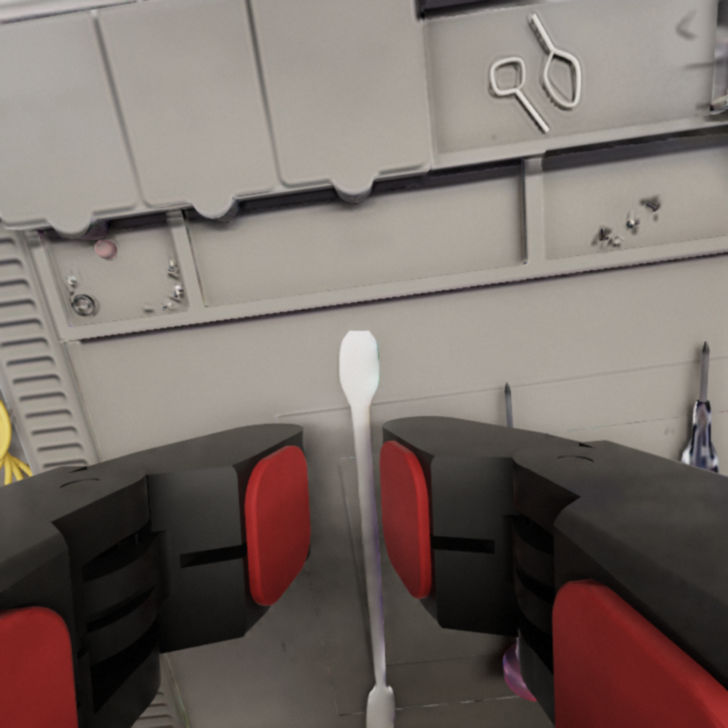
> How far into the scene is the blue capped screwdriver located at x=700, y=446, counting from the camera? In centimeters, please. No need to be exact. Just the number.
15
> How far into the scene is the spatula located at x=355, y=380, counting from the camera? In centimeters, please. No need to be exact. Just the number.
14
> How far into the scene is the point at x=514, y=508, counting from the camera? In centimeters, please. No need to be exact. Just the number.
9
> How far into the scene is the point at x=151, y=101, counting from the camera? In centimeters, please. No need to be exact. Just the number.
12
